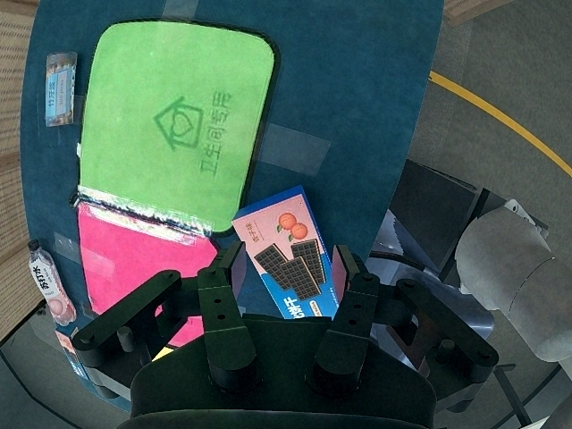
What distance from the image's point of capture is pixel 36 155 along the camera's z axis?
35.3 cm

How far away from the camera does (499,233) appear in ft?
0.987

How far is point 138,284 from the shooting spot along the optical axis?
43.4 cm

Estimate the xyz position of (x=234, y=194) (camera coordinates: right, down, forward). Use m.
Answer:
(-0.071, -0.028, 0.363)

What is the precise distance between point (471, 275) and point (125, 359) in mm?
436

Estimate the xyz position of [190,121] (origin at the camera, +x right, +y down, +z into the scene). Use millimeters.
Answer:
(-127, -123, 329)

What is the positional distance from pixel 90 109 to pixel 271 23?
0.988ft

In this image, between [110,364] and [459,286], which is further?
[459,286]

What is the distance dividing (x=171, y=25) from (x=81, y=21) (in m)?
0.190

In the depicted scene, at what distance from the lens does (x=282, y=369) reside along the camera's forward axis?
0.063 meters

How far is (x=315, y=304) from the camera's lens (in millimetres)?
375

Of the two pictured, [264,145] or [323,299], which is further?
[323,299]

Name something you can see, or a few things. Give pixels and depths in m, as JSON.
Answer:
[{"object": "clear small jar", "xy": [57, 89], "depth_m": 0.268}, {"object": "green mat", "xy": [150, 109], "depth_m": 0.323}, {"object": "clear drink bottle", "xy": [44, 272], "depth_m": 0.395}]

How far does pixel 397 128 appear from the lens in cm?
32.2

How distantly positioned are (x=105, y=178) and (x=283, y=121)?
29.5cm

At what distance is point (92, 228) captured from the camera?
397mm

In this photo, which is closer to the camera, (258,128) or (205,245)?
(258,128)

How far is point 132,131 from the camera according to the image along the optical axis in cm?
33.5
